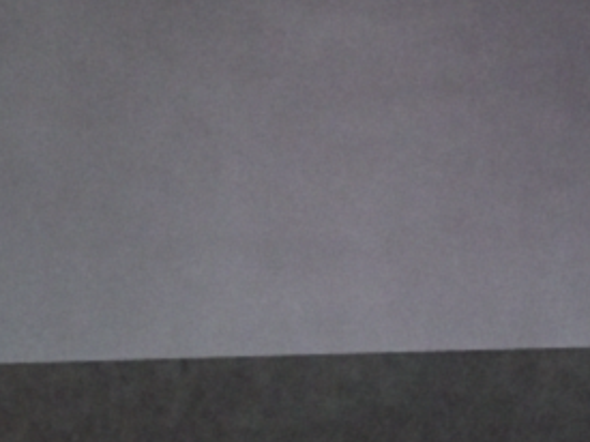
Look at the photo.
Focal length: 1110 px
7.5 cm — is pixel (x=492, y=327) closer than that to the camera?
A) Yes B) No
B) No
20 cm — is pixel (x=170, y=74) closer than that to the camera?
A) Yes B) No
A) Yes
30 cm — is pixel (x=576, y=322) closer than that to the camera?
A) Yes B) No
A) Yes
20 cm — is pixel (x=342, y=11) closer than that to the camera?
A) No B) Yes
B) Yes
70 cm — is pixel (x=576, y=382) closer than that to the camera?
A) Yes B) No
B) No
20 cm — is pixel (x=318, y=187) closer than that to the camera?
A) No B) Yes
B) Yes
